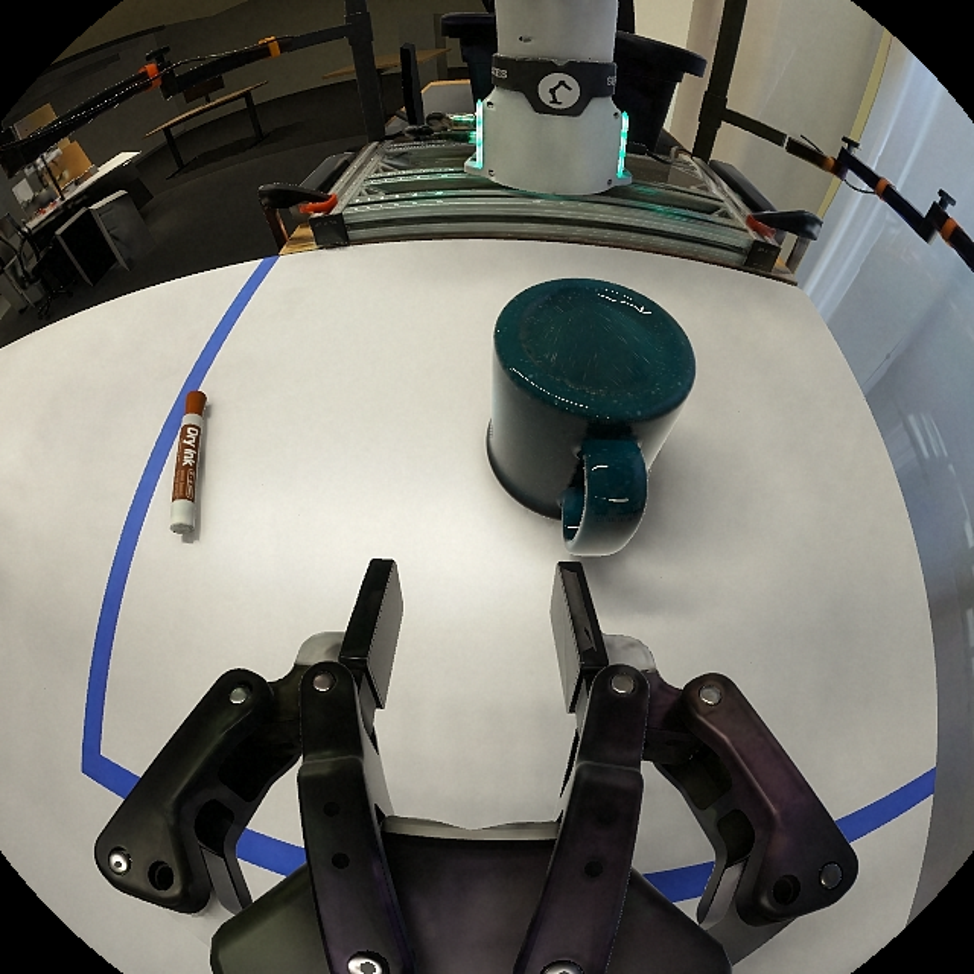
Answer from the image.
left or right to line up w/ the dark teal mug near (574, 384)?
right
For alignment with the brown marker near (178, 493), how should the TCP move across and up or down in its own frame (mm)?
left: 201, down: 30
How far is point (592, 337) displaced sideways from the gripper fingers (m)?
right: 0.051
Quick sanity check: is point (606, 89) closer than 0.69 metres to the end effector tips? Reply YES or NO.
YES
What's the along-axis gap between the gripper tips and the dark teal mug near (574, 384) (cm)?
6.9
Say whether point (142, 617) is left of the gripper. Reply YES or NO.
YES
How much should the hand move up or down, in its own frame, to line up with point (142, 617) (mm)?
down: 91
